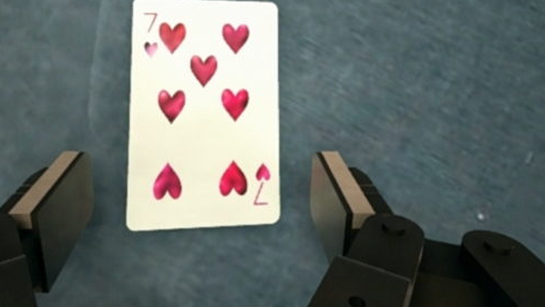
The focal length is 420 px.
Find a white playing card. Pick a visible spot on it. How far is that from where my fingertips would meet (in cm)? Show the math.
Where the fingertips would meet: at (201, 177), depth ≈ 13.6 cm
White playing card: at (201, 87), depth ≈ 16.3 cm
Forward = object depth - fingertip depth = 16.3 - 13.6 = 2.7 cm
Right of the fingertips ≈ -0.2 cm
Down from the fingertips ≈ -3.0 cm
Total distance = √(forward² + right² + down²) = √(2.7² + (-0.2)² + (-3.0)²) = 4.0 cm
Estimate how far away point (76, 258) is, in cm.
15.1
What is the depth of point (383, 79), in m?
0.166
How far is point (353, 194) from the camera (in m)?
0.105
